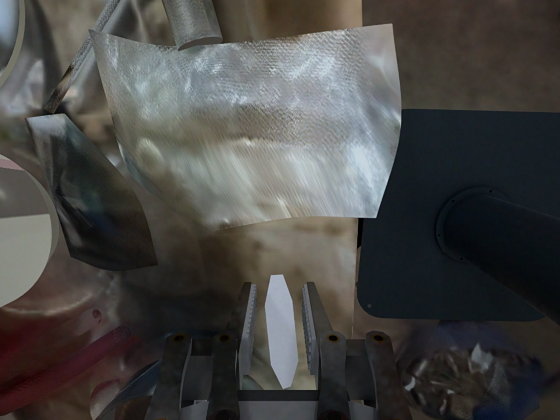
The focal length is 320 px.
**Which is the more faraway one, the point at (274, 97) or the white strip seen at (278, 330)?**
The white strip seen at (278, 330) lies farther out.

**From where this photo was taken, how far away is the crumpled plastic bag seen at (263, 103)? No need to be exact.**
15 centimetres or so.

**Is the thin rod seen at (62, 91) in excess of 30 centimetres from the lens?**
no

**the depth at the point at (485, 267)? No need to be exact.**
62 centimetres.

